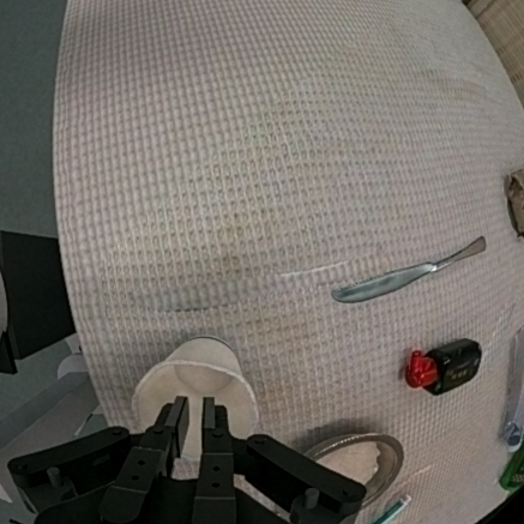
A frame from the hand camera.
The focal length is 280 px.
Which way and how far, on each of its three axes, should the hand travel to reach the silver metal knife at pixel x=342, y=294 in centimeters? Digits only. Positive means right and down and forward. Answer: (11.9, -6.1, 7.7)
Need to align with the metal bowl at pixel x=387, y=470: what's my horizontal and vertical correction in centimeters? Digits only. Positive means right and down. Answer: (18.7, 14.0)
Relative to where the hand is now, is the point at x=415, y=323 left or right? Answer: right
Along the gripper's pointing direction, would the metal bowl at pixel x=387, y=470 lie beyond a 10 cm advance? Answer yes or no. Answer: No
How far is the fingertip position from the point at x=299, y=434 in centimeters? Digits only. Answer: 14.5
Next target the point at x=254, y=18: what gripper-frame move gets the fingertips there in centimeters? Digits only. Count right and down and forward as positive. Answer: (5.3, -35.8, 7.3)
how far ahead along the gripper direction is the black bottle at pixel x=457, y=368
Use centimeters. Digits only. Answer: 4.6
Find the left/right offset of the black bottle at pixel x=457, y=368 relative to the tips of the gripper. Use centimeters. Digits only. Positive means right. Answer: 24.8
